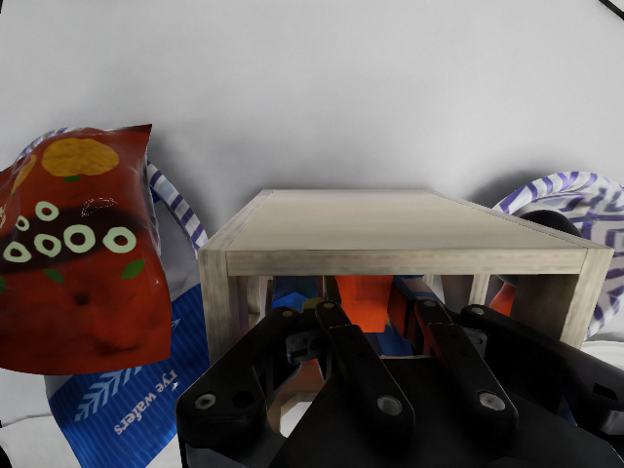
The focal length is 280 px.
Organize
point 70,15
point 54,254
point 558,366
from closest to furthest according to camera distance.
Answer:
point 558,366 < point 54,254 < point 70,15

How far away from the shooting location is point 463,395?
0.071 metres

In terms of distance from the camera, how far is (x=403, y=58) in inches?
7.91

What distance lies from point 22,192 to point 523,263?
0.222 meters

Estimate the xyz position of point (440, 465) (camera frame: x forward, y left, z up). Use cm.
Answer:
(6.0, -2.8, -5.0)

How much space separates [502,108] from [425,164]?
2.69 inches

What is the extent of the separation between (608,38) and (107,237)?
0.353m

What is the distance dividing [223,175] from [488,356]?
0.206m

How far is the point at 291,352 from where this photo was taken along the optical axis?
4.42 inches

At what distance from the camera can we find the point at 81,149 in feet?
0.481

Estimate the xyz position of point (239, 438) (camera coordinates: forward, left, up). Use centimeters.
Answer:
(7.0, 1.8, -5.2)

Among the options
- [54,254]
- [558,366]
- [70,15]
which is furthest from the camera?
[70,15]

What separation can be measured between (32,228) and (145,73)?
0.426 ft

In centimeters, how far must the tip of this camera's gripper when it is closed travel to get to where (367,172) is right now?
10.0

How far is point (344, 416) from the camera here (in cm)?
7.2

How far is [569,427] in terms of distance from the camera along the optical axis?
0.229 ft

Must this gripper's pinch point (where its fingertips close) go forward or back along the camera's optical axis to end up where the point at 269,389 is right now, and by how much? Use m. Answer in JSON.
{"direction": "back", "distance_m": 0.070}

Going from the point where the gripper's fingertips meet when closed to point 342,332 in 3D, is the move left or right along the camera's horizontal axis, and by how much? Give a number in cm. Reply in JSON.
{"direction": "left", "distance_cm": 1.8}

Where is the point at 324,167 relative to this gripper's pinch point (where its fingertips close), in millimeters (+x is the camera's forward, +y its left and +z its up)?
(53, 18, 86)

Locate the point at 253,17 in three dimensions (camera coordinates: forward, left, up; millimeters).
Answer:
(192, 40, 151)

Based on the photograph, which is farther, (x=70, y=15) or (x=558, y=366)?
(x=70, y=15)

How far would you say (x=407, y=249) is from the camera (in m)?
0.092

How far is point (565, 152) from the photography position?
22.2 cm

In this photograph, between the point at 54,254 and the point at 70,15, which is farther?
the point at 70,15

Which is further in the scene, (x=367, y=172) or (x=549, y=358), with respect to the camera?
(x=367, y=172)

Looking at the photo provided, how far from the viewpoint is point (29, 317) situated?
0.484 ft

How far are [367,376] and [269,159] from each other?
0.594 ft
